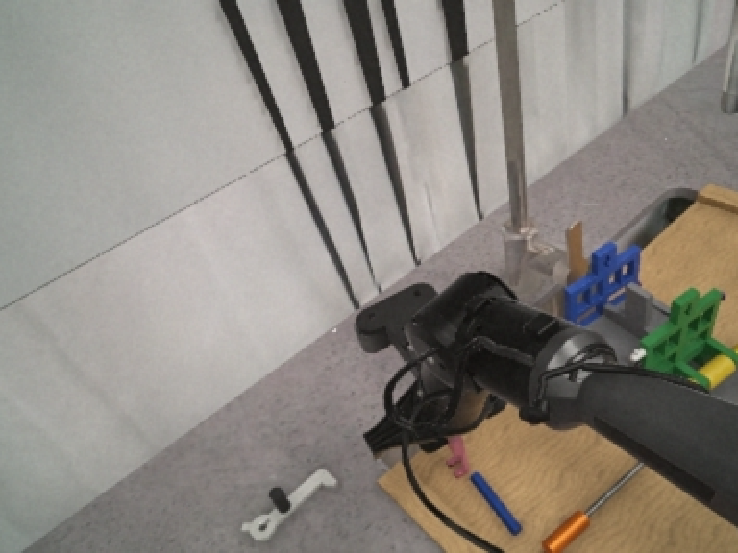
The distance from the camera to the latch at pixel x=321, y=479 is 64 cm.
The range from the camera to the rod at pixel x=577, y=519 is 54 cm.
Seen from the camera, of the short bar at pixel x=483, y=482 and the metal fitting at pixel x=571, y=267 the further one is the metal fitting.
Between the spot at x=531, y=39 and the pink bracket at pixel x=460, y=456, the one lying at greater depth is the spot at x=531, y=39.
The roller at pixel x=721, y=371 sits 60 cm from the camera.
